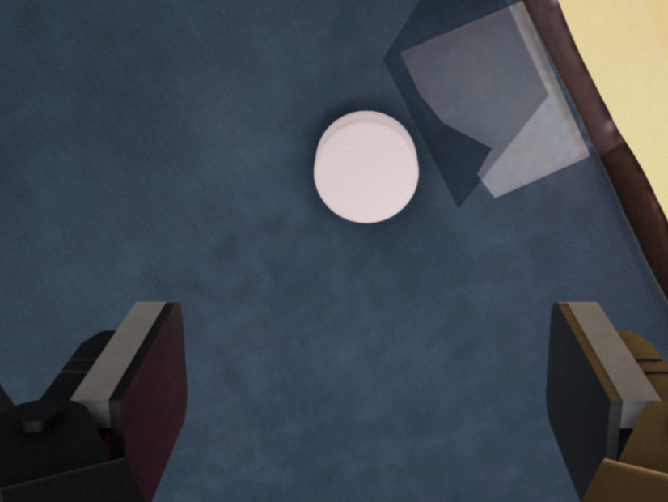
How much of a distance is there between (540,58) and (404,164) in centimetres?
5.4

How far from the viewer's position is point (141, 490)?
13.0 centimetres

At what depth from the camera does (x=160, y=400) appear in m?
0.14

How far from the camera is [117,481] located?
0.09 meters

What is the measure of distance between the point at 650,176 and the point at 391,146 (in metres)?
0.09

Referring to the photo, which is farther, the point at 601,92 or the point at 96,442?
the point at 601,92

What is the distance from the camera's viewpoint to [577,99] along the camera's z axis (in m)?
0.28

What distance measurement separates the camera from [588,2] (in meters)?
0.27

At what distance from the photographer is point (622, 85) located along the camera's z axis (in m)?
0.28

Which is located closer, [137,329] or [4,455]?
[4,455]

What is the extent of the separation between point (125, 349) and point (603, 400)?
6.7 cm

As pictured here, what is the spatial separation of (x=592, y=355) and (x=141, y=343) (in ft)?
0.21

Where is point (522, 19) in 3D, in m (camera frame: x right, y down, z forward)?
(0.057, -0.070, 0.272)

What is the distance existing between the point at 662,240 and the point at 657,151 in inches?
1.15

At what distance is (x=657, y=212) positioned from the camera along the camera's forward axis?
28.7cm

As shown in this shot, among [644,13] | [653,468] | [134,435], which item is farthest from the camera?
[644,13]

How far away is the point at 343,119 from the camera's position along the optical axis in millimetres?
279

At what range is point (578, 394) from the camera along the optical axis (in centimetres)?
13.3

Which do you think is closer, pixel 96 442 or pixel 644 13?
pixel 96 442

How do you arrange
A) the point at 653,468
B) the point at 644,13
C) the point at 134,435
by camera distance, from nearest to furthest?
the point at 653,468
the point at 134,435
the point at 644,13

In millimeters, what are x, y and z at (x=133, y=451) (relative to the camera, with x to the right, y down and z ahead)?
(-27, 27, 125)

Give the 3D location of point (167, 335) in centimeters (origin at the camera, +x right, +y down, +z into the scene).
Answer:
(-2.6, 1.3, 14.5)

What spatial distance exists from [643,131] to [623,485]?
21.2 centimetres
